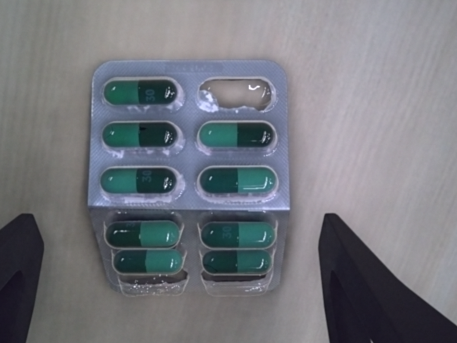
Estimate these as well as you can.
Measure the width of the green capsule blister pack at (188, 214) from the image.
(a) 286 millimetres
(b) 97 millimetres
(c) 56 millimetres
(d) 166 millimetres
c
The green capsule blister pack at (188, 214) — depth?
(a) 225 millimetres
(b) 131 millimetres
b
